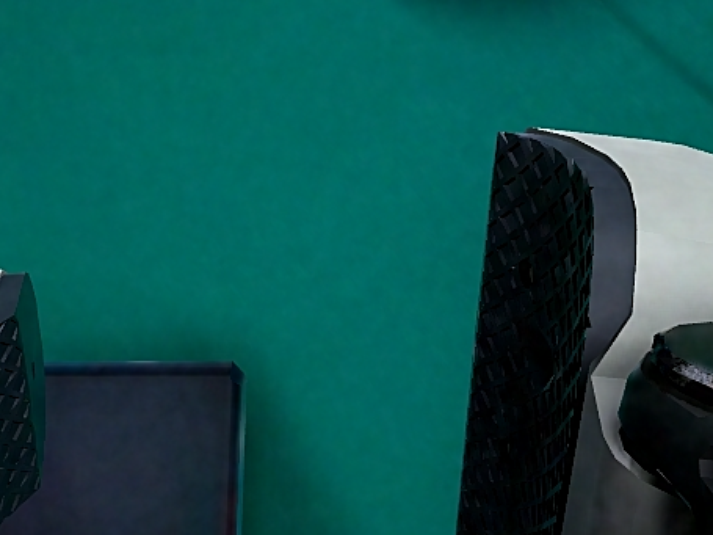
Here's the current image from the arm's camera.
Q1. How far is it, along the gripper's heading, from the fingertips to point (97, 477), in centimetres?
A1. 1.7 cm.

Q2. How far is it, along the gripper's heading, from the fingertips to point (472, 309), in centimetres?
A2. 5.9 cm.

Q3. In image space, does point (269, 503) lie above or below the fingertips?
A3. Below.

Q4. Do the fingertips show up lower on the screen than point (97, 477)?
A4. No.

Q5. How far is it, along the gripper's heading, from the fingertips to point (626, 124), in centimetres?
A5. 8.7 cm.

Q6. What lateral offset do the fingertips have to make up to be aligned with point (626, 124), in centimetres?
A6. 8.1 cm right.

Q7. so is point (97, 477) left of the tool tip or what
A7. Yes.

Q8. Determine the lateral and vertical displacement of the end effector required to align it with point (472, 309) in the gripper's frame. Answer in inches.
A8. 1.7 in right, then 1.1 in down.

